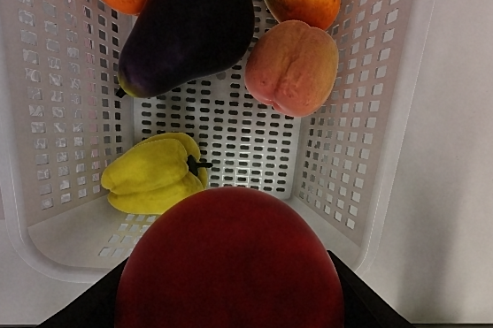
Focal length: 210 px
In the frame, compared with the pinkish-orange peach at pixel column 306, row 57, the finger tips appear lower.
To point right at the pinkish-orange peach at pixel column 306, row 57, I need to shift 2.0 inches to the right and 3.3 inches up.
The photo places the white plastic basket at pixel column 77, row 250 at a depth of 6.4 inches.
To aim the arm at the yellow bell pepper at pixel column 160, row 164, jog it 2.4 inches to the left and 0.3 inches up.
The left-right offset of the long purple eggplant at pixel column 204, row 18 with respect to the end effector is 0.9 inches to the left.
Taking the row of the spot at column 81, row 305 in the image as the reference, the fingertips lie above it.
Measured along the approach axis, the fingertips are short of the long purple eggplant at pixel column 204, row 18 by 4.3 inches.
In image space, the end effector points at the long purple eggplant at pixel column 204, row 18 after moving up.
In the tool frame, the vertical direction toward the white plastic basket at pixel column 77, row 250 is down.
